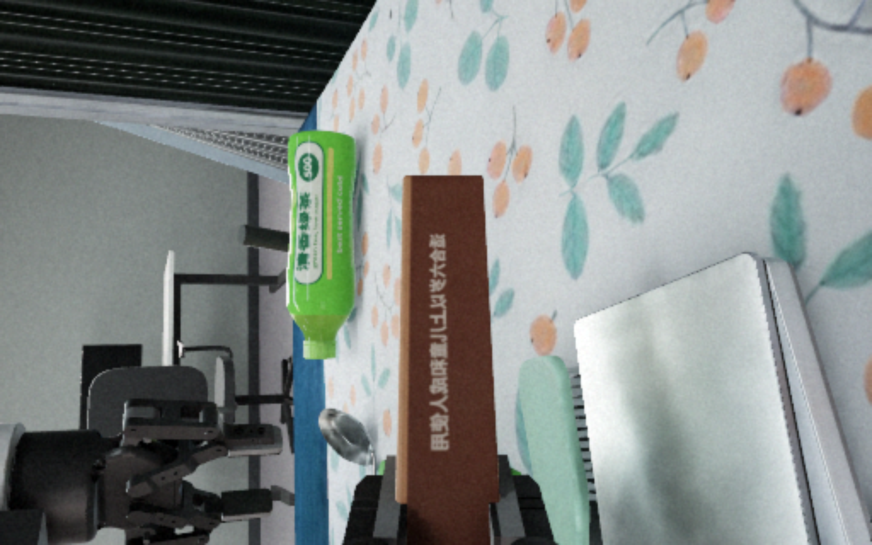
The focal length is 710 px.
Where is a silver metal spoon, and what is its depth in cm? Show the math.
Pixel: (331, 419)
Edges: (337, 454), (364, 427)
Size in the image = sqrt((364 - 337)^2 + (454 - 427)^2) = 38 px
Real size ≈ 3.5 cm
Depth = focal length * real size / size in the image = 710 * 3.5 / 38 = 65.4 cm
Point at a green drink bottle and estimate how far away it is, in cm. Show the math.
Pixel: (331, 162)
Edges: (321, 129), (321, 340)
Size in the image = 340 - 129 = 211 px
Real size ≈ 19.2 cm
Depth = focal length * real size / size in the image = 710 * 19.2 / 211 = 64.6 cm
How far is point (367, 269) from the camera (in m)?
0.641
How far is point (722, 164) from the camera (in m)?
0.253
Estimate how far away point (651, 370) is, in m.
0.257
